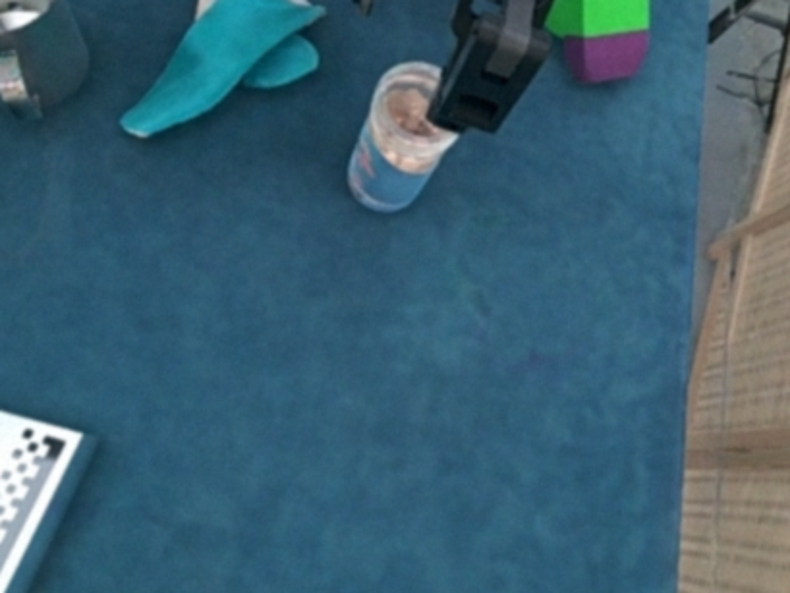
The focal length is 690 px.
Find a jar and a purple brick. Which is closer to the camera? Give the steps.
Jar: at (379, 184), depth ≈ 43.0 cm
Purple brick: at (611, 53), depth ≈ 54.5 cm
Comparison: 43.0 < 54.5
Closer: jar
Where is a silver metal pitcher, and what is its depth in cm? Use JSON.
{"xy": [10, 49], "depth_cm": 36.7}
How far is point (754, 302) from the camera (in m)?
1.289
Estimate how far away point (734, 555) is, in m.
0.994
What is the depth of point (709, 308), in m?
1.415
